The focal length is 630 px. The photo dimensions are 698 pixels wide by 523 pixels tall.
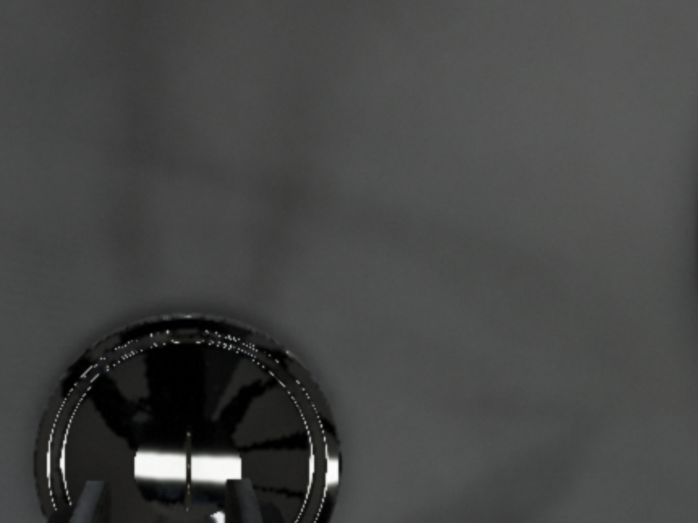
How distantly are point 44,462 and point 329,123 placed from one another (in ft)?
0.465

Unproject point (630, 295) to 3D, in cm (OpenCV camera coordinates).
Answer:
(8.5, 1.0, 23.6)

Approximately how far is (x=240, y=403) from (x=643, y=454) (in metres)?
0.134

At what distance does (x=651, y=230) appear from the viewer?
0.235 meters

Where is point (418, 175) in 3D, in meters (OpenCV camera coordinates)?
(0.019, -0.028, 0.212)

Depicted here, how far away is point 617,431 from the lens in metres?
0.240

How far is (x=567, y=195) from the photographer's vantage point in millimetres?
226

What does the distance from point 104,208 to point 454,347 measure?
122 mm

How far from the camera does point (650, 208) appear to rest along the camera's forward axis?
0.234 meters

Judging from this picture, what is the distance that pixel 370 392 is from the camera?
21.6 cm

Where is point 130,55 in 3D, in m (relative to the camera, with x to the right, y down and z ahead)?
(-0.068, -0.065, 0.183)

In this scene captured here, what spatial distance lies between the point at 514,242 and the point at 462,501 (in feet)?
0.285

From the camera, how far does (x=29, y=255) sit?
180mm

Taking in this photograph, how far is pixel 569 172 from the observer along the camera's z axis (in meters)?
0.226

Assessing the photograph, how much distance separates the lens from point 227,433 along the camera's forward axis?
200 millimetres

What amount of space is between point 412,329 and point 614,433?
75 millimetres

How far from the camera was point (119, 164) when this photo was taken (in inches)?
7.29

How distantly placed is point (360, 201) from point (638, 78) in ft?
0.312
